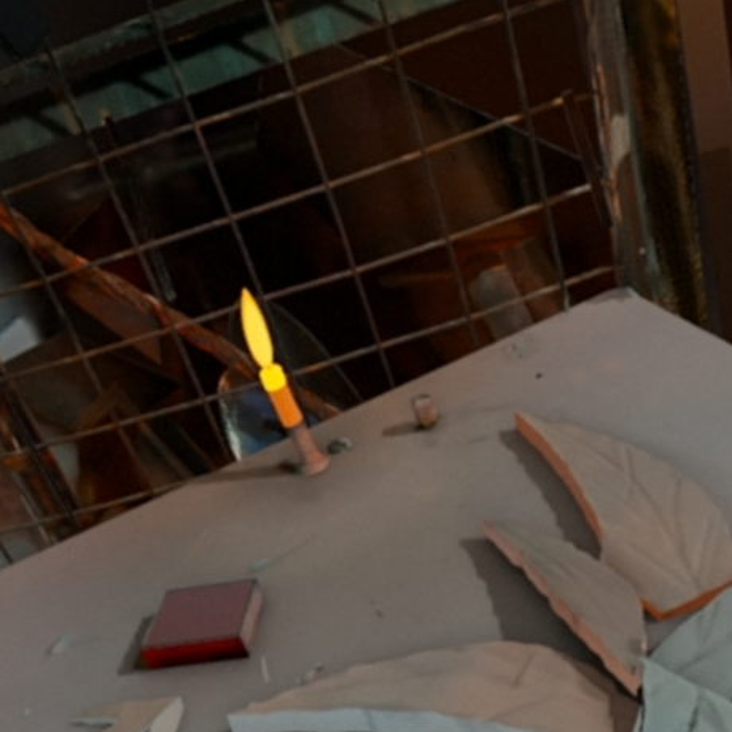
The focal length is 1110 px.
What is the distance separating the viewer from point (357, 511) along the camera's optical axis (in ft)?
1.878

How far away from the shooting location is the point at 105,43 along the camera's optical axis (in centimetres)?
59.7

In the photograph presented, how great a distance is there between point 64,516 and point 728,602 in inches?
18.14

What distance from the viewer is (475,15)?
1011 mm

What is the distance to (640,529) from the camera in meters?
0.480

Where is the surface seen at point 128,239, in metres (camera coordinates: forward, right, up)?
(0.959, -0.206, 0.107)

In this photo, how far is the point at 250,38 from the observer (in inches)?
24.01

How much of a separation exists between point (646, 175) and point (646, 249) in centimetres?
4.9

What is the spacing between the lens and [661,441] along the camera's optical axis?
1.805ft

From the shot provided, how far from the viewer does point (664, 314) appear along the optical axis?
657 mm

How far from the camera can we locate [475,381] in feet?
2.144

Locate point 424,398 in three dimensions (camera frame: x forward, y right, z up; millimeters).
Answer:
(614, 32, -19)
